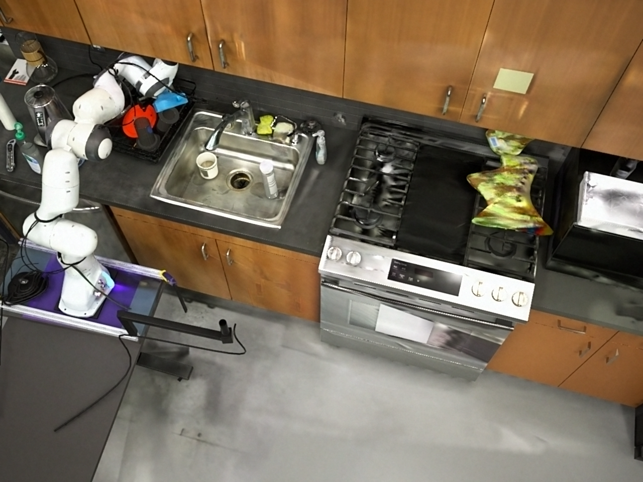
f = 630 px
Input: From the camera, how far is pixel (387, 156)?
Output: 2.50 m
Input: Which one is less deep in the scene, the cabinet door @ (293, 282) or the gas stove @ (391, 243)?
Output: the gas stove
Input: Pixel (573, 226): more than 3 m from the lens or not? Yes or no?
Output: no
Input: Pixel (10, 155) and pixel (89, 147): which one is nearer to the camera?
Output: pixel (89, 147)
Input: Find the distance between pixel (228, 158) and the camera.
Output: 2.74 m
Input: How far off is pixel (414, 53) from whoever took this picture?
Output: 1.85 m
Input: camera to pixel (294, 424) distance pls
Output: 2.90 m
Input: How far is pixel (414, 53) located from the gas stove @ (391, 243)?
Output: 0.71 m
